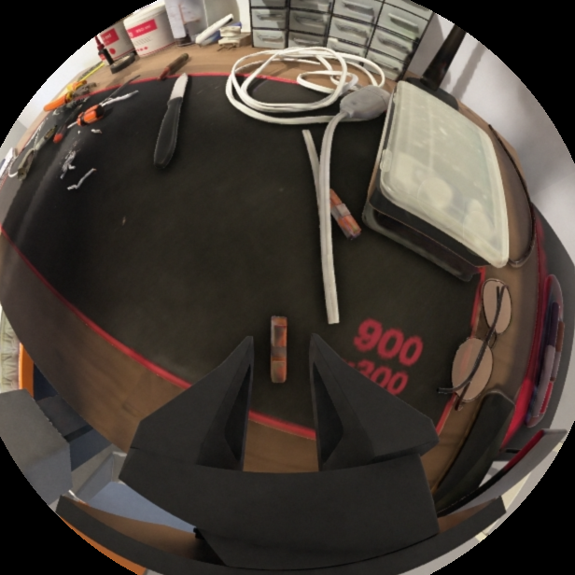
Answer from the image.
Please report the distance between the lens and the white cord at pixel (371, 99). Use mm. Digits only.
136
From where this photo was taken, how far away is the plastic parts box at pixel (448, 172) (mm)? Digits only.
99
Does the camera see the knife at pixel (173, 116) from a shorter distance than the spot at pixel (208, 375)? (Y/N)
N
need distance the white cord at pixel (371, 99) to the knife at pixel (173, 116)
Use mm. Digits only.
181
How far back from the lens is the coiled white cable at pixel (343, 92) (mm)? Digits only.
146
